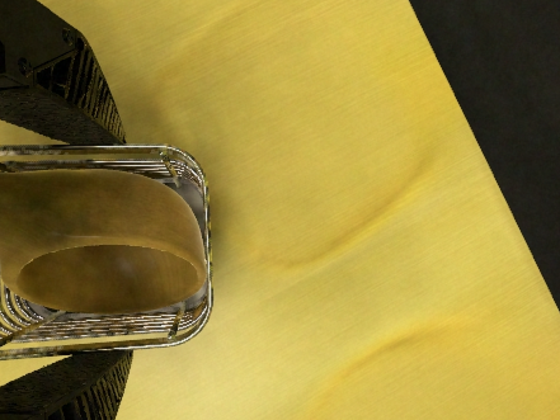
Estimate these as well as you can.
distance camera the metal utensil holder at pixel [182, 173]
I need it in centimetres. 22.5
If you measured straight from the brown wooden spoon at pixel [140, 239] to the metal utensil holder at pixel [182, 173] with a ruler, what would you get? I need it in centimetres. 5.6
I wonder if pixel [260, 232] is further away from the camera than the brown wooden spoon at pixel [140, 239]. yep
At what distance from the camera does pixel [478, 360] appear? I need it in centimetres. 31.6
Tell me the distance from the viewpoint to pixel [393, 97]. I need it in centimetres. 32.2
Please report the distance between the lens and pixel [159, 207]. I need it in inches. 7.6
